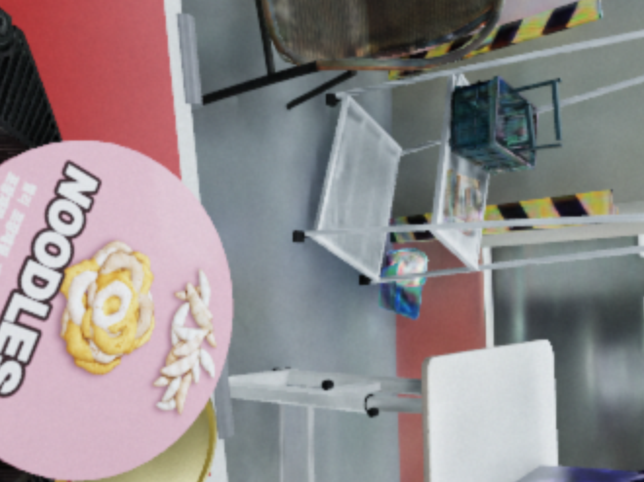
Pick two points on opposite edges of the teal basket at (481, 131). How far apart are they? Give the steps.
Real size ≈ 30.2 cm
Opposite edges: (451, 127), (561, 123)
Apparent size = √((561 − 451)² + (127 − 123)²) = 110 px
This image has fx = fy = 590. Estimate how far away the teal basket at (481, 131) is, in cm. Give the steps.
Distance from the camera = focal length × real size ÷ apparent size = 590 × 30.2 ÷ 110 = 162.0 cm
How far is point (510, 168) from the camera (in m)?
1.830
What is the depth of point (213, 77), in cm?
160.1
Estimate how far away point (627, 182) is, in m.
1.765
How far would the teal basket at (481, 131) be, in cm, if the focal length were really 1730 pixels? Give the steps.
Distance from the camera = focal length × real size ÷ apparent size = 1730 × 30.2 ÷ 110 = 475.0 cm
